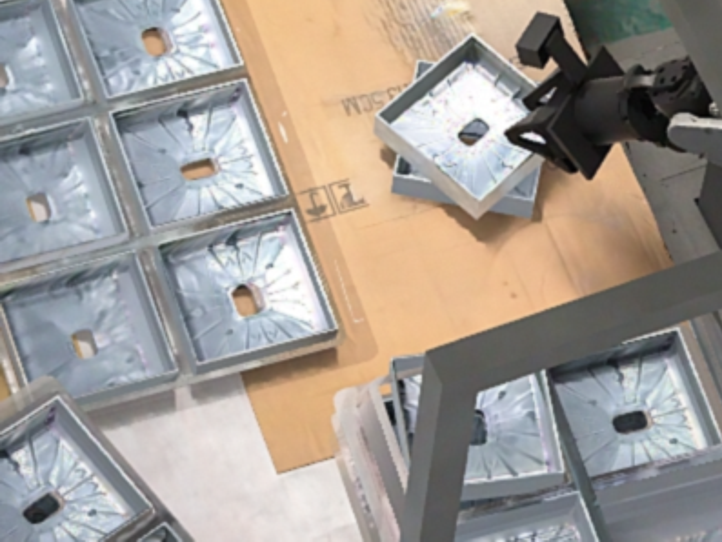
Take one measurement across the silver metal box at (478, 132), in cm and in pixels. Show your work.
Real size ~ 13.7 cm
Opposite edges: (421, 75), (524, 178)
Size in the image = sqrt((524 - 421)**2 + (178 - 75)**2) = 146 px
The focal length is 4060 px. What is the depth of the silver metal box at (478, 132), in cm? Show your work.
Distance from the camera = focal length * real size / size in the image = 4060 * 13.7 / 146 = 381.0 cm
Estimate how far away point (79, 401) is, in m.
3.548
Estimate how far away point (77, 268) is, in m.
3.619
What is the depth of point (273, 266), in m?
3.665
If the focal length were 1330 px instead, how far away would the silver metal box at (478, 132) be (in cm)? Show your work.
Distance from the camera = focal length * real size / size in the image = 1330 * 13.7 / 146 = 124.8 cm
